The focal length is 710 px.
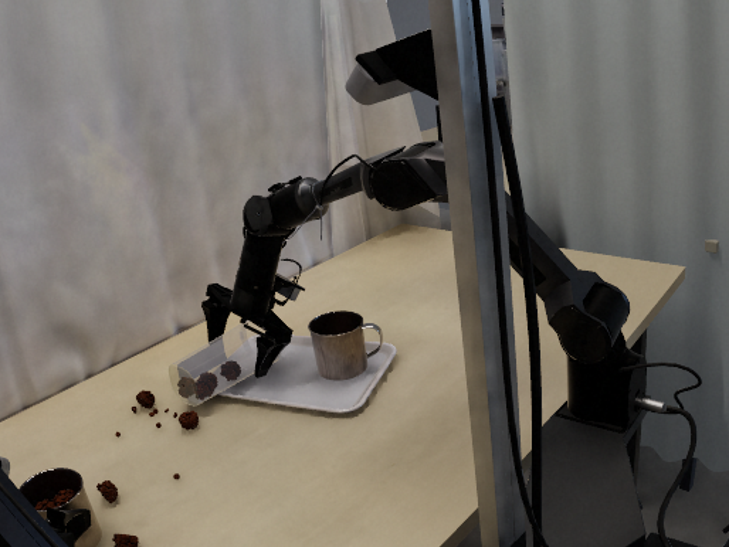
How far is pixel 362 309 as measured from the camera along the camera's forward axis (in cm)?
129.5

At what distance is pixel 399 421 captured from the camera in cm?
95.0

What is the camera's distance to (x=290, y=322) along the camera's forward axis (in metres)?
1.279

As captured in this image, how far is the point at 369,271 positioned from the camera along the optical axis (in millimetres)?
1461

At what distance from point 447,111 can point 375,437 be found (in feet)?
1.923

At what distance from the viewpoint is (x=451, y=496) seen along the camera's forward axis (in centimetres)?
79.2

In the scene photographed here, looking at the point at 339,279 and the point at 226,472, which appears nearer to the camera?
the point at 226,472

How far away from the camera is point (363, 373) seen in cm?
107.4

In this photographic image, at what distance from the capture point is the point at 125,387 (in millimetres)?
1111

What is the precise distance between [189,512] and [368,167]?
468mm

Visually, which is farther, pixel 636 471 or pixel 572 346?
pixel 636 471

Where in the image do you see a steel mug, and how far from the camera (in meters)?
[338, 359], 1.045 meters

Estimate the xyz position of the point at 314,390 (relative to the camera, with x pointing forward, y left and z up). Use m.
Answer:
(1.044, 0.075, -0.173)

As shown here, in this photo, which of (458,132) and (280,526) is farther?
(280,526)

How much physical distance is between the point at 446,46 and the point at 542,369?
0.703m

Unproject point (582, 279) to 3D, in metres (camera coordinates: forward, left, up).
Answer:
(0.795, -0.250, -0.010)

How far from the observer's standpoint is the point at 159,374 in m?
1.142

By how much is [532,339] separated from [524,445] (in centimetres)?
41.0
